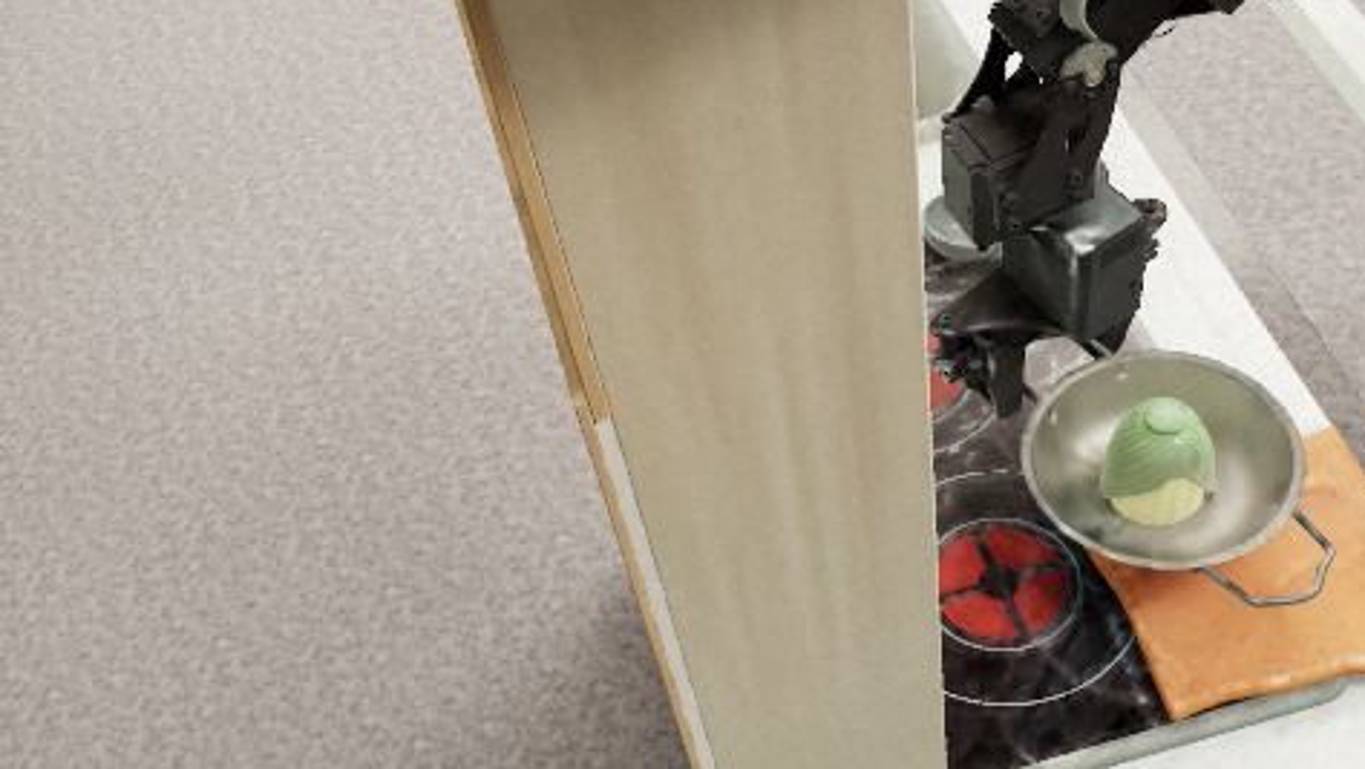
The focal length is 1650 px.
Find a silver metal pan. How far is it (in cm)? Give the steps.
Pixel: (1251, 465)
Edge pixels: (1029, 414), (1297, 503)
Apparent size = √((1297 − 1029)² + (503 − 414)²) = 282 px
True size ≈ 9.9 cm
Depth = focal length × true size / apparent size = 1650 × 9.9 / 282 = 57.9 cm
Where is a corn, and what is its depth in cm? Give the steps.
Pixel: (1141, 453)
Edge pixels: (1103, 460), (1214, 460)
Apparent size = 1214 − 1103 = 111 px
True size ≈ 3.8 cm
Depth = focal length × true size / apparent size = 1650 × 3.8 / 111 = 56.5 cm
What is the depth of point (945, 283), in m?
0.742
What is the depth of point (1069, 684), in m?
0.616
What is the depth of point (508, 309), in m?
1.671
